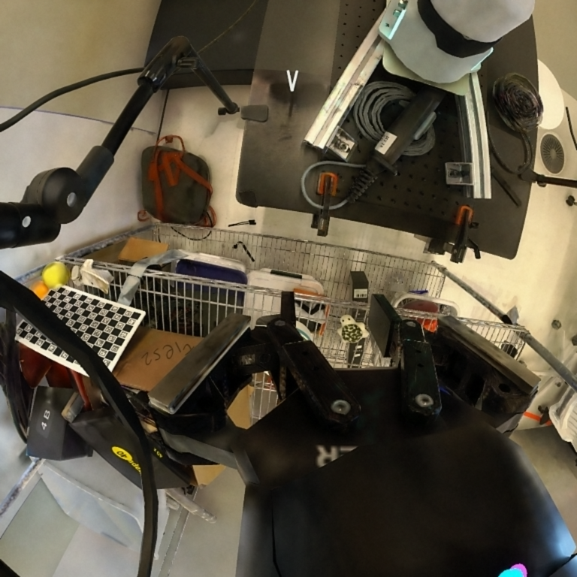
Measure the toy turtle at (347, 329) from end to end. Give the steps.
Physical span ≈ 5.6 cm
Opposite edges: (338, 334), (362, 322)
Span in the image = √((362 - 338)² + (334 - 322)²) = 27 px
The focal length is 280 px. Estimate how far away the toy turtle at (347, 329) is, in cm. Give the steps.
Distance = focal length × physical span / span in the image = 280 × 5.6 / 27 = 58.1 cm
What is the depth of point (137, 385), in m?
0.46
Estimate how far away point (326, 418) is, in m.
0.07
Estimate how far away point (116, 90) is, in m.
0.73
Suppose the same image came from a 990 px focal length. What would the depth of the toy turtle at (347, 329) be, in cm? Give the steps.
Distance = focal length × physical span / span in the image = 990 × 5.6 / 27 = 205.3 cm
